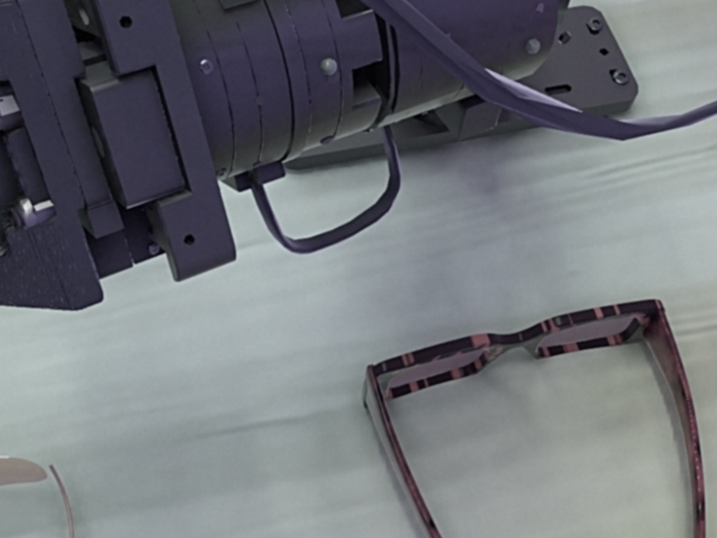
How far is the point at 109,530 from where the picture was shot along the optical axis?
0.481m

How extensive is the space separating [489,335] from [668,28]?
25.7 centimetres

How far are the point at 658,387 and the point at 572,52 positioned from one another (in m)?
0.198

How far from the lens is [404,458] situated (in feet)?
1.535

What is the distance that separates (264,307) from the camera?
0.541 meters

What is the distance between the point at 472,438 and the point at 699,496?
4.03 inches

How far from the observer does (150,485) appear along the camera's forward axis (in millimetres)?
492

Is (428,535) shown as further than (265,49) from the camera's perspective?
Yes

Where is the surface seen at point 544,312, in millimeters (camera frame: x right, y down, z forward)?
(90, 21, 550)

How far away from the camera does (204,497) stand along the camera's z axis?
0.491 meters

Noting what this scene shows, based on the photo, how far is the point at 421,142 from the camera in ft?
1.928

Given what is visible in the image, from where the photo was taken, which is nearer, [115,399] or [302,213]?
[115,399]

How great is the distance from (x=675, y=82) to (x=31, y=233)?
0.480m

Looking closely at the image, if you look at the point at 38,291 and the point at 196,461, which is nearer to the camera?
the point at 38,291

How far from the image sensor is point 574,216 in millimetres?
580

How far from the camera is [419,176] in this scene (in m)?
0.587

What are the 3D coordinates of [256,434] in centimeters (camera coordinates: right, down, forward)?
(-4.5, 7.4, 50.7)
